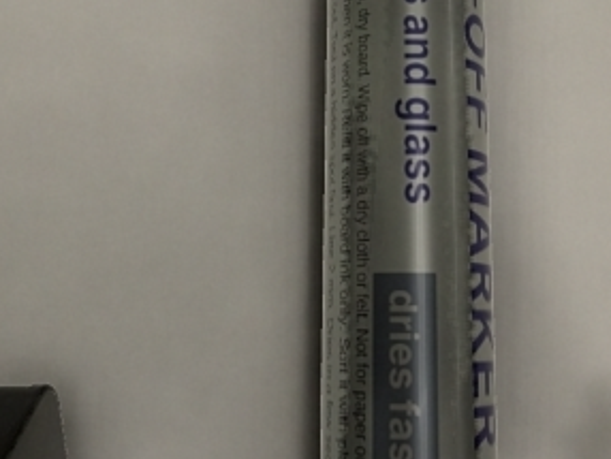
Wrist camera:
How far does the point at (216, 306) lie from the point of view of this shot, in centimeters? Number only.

10.3

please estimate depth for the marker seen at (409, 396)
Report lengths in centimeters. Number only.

8.1

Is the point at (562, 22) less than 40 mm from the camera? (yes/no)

No

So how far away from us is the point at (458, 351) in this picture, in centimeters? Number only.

8.3

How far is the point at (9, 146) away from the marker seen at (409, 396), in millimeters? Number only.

60

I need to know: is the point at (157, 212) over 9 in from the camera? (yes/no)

No

